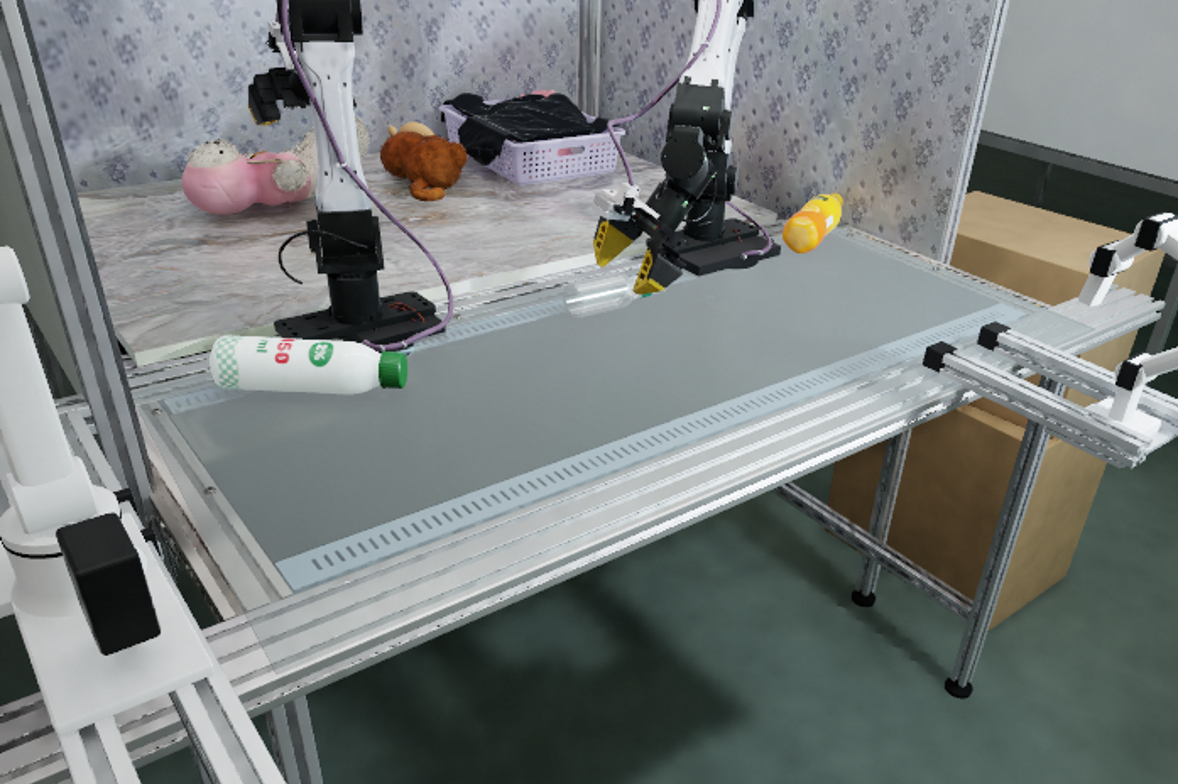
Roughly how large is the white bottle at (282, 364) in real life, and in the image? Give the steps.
True size ~ 18.7 cm
Edges: (209, 361), (378, 369)
Apparent size = sqrt((378 - 209)**2 + (369 - 361)**2) = 169 px
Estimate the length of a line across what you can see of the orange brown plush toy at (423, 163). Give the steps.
True size ~ 16.2 cm
Edges: (383, 144), (456, 180)
Apparent size = sqrt((456 - 383)**2 + (180 - 144)**2) = 81 px
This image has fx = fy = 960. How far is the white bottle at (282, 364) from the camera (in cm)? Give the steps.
Depth = focal length * true size / apparent size = 960 * 18.7 / 169 = 106.2 cm
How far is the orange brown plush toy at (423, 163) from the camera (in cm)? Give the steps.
Depth = focal length * true size / apparent size = 960 * 16.2 / 81 = 192.0 cm
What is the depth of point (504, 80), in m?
2.110
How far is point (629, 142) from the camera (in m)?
2.197
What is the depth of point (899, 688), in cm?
185.4
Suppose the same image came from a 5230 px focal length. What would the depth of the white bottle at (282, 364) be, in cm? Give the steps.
Depth = focal length * true size / apparent size = 5230 * 18.7 / 169 = 578.7 cm
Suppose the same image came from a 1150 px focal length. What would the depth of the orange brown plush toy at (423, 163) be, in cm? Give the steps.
Depth = focal length * true size / apparent size = 1150 * 16.2 / 81 = 230.0 cm
